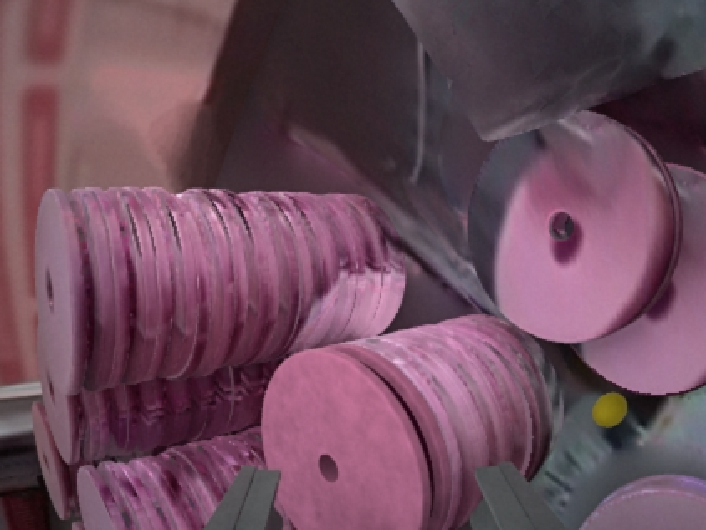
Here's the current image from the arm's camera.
Work out how far the pink spool at pixel [332, 448] is from the camera's viewpoint. Use a full sentence.
Answer: Seen from the camera, the pink spool at pixel [332, 448] lies at a depth of 18.0 cm.
Please report the distance between the lens and pixel [61, 106]. Use a full sentence.
Answer: The picture puts pixel [61, 106] at a depth of 31.6 cm.
I need to know if pixel [54, 351] is closer than 8 cm to the camera. Return a boolean.
Answer: False
How far is pixel [94, 330] from me, looking through this camera? Use a full sentence.
Answer: The distance from the camera to pixel [94, 330] is 18.5 cm.
